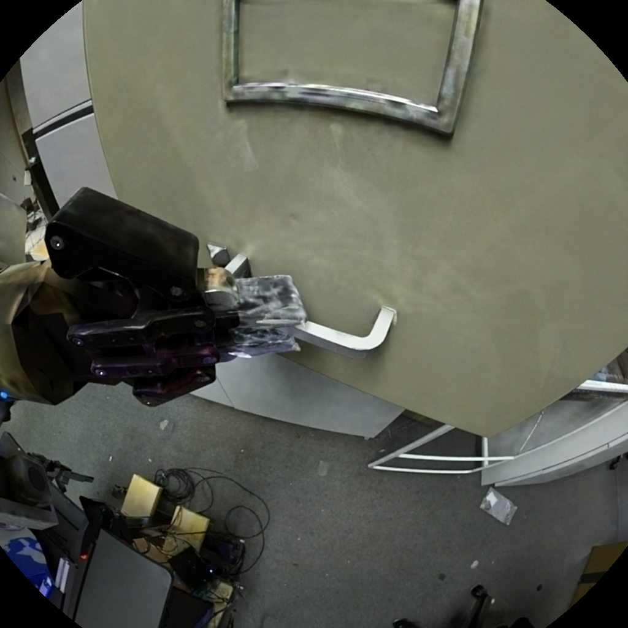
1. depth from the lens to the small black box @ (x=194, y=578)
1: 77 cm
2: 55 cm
2
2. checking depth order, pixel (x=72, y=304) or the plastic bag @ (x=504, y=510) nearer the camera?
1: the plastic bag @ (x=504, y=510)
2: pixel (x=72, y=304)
2
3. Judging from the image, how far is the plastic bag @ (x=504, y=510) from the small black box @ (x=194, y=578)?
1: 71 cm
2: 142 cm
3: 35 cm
2
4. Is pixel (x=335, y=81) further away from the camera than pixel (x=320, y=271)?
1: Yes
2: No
2
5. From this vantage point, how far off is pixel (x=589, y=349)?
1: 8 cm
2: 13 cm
1
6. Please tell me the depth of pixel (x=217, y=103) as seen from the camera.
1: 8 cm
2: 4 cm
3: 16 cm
1
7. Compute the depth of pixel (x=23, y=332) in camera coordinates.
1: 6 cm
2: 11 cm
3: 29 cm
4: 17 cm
1
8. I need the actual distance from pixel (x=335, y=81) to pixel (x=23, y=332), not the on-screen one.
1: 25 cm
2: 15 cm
2
